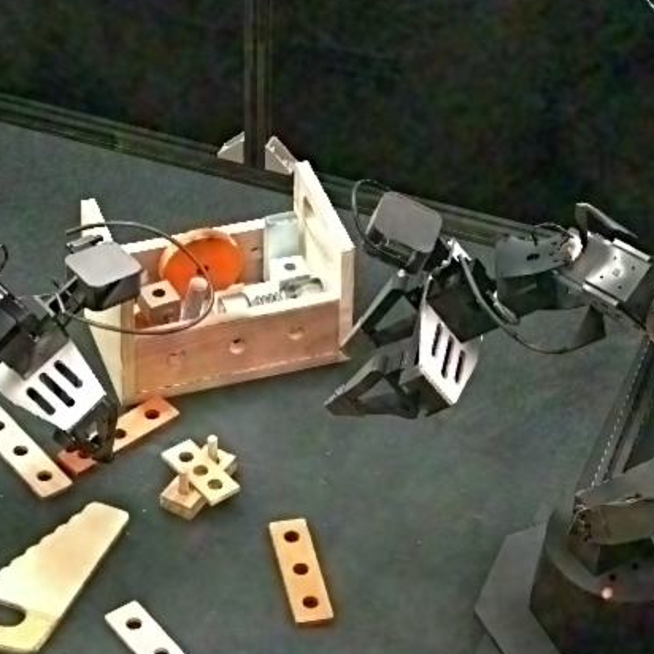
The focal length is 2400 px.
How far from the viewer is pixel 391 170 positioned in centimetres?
223.2

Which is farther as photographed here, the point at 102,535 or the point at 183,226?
the point at 183,226

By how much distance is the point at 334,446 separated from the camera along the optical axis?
2006 millimetres

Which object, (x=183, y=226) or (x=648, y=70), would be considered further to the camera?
(x=183, y=226)

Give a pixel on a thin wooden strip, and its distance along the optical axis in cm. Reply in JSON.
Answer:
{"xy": [180, 450], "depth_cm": 196.8}

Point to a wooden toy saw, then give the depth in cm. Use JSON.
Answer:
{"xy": [43, 575], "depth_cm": 187.8}

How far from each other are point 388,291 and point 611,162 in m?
0.397

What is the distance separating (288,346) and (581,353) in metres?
0.262

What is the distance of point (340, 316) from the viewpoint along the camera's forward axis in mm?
2050

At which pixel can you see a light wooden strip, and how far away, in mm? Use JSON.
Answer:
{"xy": [29, 461], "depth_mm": 1975}

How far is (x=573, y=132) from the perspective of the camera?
2130 mm

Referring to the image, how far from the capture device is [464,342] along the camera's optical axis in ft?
5.796

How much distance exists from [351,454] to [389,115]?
0.358m

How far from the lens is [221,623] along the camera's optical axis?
1.855 meters

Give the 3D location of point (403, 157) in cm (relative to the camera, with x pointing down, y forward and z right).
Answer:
(-15.6, 221.7, 7.1)

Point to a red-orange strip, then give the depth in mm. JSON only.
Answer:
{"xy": [137, 427], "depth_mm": 2008}

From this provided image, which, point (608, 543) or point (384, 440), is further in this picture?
point (384, 440)

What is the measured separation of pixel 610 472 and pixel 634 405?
0.086 m

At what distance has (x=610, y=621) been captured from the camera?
176.2 cm

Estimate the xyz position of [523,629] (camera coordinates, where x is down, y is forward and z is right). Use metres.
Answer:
(0.230, 1.822, 0.149)

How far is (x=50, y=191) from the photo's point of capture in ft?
7.401
